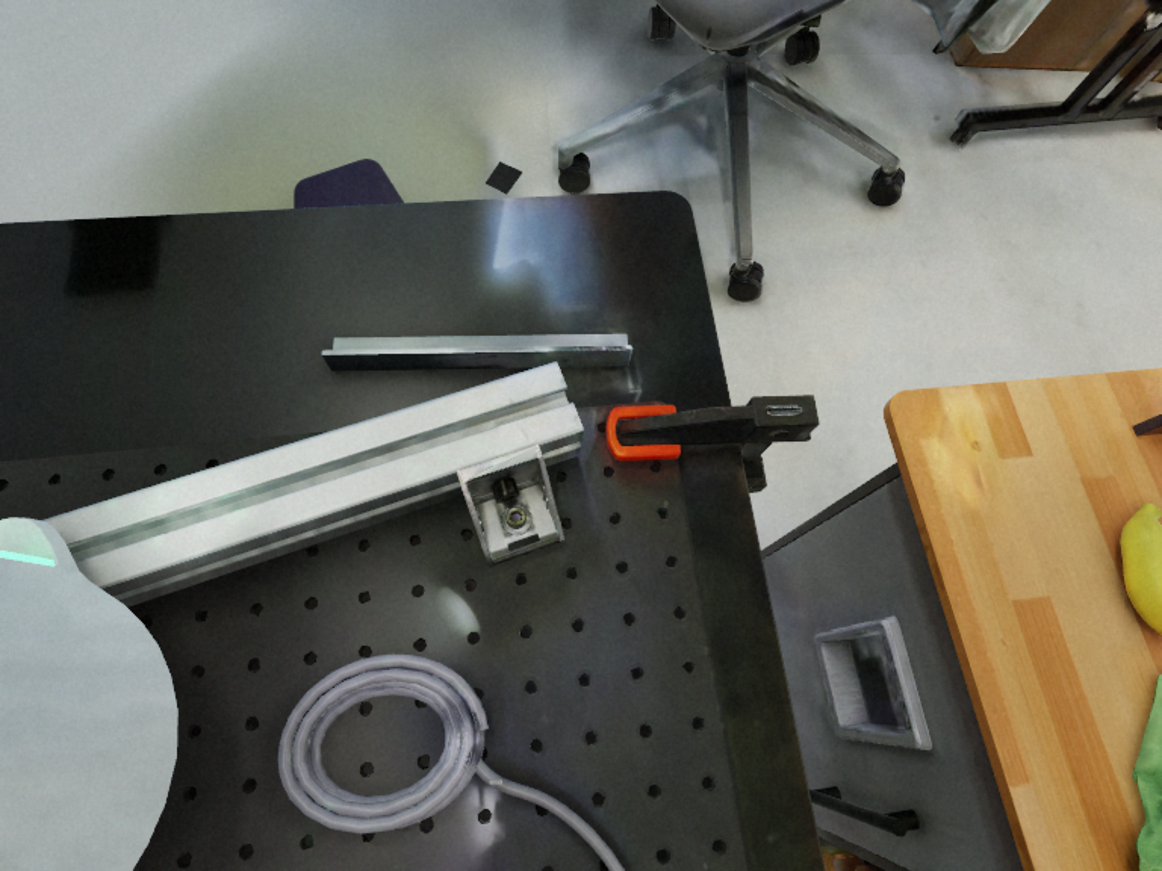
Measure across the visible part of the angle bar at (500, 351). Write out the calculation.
True span: about 17.0 cm
Edge pixels: (320, 354), (632, 349)
Span in the image = sqrt((632 - 320)^2 + (354 - 349)^2) = 312 px
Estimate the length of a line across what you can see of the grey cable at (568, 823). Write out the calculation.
True span: about 7.2 cm
Edge pixels: (479, 761), (617, 858)
Span in the image = sqrt((617 - 479)^2 + (858 - 761)^2) = 169 px
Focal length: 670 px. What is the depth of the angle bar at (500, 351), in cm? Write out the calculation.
Distance = focal length * true span / span in the image = 670 * 17.0 / 312 = 36.5 cm
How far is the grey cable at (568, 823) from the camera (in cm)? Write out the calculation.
Distance = focal length * true span / span in the image = 670 * 7.2 / 169 = 28.5 cm
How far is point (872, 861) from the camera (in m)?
0.687
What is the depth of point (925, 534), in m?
0.517
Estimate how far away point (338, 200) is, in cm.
119.6
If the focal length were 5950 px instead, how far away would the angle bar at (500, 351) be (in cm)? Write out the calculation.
Distance = focal length * true span / span in the image = 5950 * 17.0 / 312 = 324.2 cm
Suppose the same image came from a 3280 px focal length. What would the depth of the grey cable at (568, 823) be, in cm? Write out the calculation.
Distance = focal length * true span / span in the image = 3280 * 7.2 / 169 = 139.7 cm
